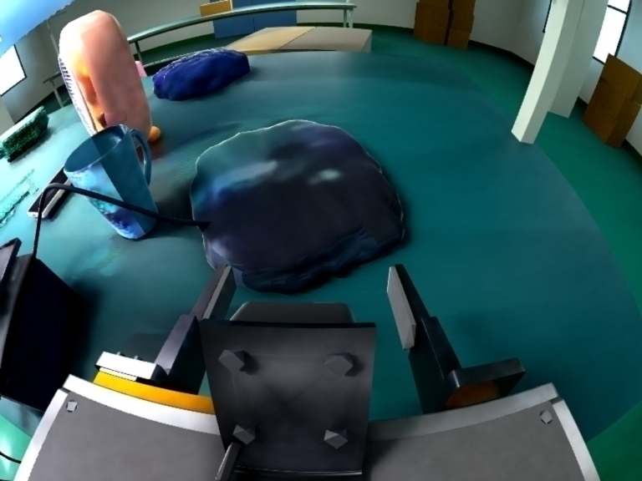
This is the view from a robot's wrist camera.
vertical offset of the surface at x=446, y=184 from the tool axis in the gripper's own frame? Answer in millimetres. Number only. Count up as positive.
-17
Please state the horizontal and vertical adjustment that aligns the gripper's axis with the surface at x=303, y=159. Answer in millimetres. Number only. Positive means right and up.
[-15, 15]
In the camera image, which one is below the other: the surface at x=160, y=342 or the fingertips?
the surface at x=160, y=342
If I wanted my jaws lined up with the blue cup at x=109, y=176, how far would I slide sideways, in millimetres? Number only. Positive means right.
-200
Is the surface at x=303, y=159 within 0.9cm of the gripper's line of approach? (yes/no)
no
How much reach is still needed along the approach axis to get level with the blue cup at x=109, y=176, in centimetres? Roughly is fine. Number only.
10
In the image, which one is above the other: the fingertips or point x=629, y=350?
the fingertips
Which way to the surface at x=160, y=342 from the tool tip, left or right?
left
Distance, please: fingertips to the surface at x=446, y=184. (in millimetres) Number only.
288
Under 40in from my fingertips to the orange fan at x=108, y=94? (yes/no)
yes
